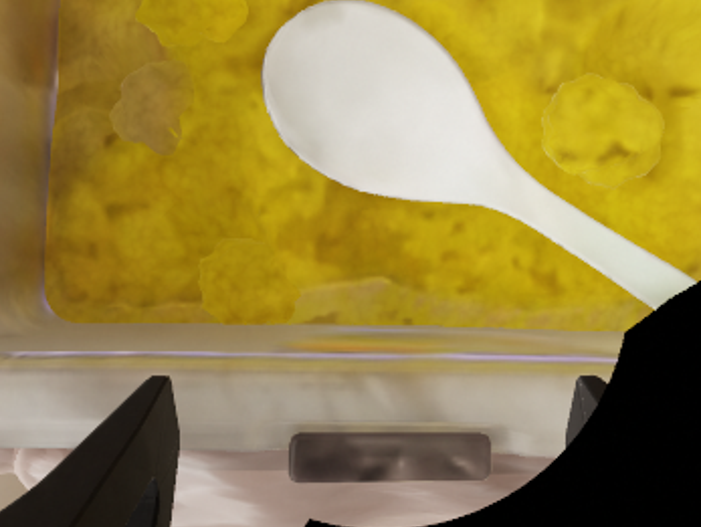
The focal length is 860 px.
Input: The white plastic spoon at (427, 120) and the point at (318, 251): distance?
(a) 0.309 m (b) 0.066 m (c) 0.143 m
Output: b
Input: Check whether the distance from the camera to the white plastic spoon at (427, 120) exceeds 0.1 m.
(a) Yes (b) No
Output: a
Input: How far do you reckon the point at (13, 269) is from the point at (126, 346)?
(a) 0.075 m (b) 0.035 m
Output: a
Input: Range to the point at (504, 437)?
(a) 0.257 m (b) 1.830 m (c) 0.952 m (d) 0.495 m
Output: a
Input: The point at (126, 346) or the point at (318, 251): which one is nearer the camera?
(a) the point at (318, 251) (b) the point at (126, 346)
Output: b
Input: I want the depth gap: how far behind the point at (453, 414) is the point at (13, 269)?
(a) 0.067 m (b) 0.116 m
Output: a
